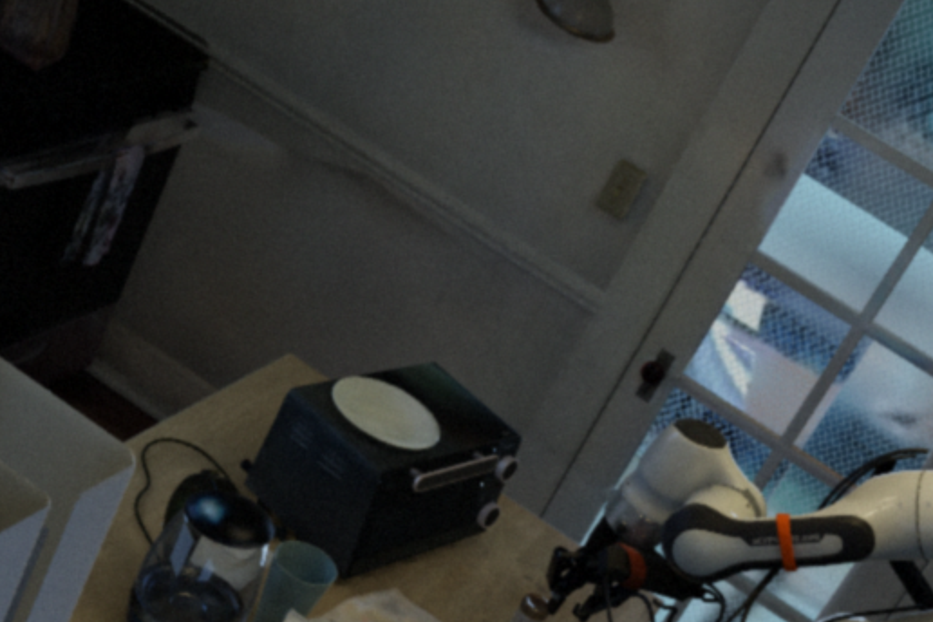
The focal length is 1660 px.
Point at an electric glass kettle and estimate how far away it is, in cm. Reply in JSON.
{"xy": [170, 601], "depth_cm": 208.3}
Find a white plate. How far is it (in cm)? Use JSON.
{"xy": [386, 424], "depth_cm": 246.1}
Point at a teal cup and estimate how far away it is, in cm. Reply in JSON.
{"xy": [302, 583], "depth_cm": 219.2}
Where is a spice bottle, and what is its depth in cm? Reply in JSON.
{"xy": [536, 610], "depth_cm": 244.2}
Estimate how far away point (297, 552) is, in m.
2.269
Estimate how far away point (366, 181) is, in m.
3.909
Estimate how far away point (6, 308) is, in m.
3.671
